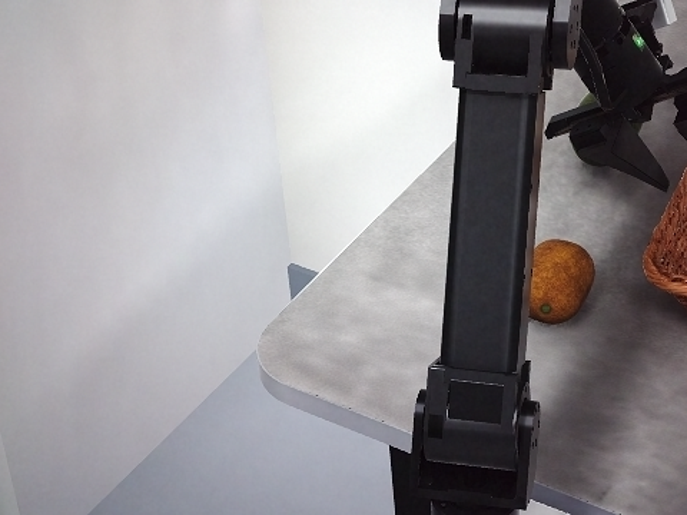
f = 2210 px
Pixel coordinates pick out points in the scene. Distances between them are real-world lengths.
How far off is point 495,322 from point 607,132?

I'd say 0.37 metres.

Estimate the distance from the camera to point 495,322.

About 1.45 metres from the camera.

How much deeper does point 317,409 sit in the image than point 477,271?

I'd say 0.27 metres.

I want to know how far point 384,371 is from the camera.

Roughly 1.73 metres from the viewpoint.

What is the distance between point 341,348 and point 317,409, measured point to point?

It's about 0.06 metres.

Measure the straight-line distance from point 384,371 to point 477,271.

0.30 metres or so.

